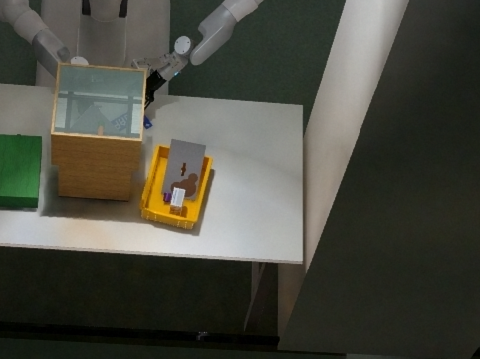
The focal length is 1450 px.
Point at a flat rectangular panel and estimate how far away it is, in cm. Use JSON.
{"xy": [177, 159], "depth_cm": 453.7}
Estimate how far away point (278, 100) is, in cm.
563.2
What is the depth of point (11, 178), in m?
4.414
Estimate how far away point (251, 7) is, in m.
4.525
